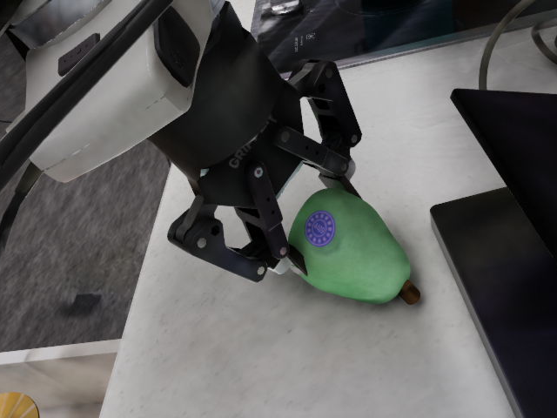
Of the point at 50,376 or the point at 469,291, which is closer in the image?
the point at 469,291

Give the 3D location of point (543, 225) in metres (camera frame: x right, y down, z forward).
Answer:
(0.108, 0.007, 0.209)

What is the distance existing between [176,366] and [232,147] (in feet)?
0.554

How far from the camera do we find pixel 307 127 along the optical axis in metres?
0.486

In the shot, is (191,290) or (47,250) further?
(47,250)

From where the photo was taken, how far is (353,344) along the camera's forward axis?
0.315m

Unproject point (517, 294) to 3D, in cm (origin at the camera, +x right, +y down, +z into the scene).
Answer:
(13.5, 4.8, 29.1)

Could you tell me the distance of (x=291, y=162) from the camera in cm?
30.1

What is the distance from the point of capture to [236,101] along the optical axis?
23.5 centimetres

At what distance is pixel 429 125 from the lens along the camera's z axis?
0.441 m

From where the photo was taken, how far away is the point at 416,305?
32.3cm

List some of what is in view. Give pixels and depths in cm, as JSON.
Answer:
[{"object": "green pear plush toy", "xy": [322, 231], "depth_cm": 31.3}]

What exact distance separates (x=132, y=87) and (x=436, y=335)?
230 millimetres

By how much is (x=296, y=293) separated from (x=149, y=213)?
1.611 metres

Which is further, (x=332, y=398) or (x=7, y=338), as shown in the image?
(x=7, y=338)

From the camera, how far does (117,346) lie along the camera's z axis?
1.477ft

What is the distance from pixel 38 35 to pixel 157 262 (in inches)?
9.58

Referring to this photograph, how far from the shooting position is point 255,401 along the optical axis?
30.6cm
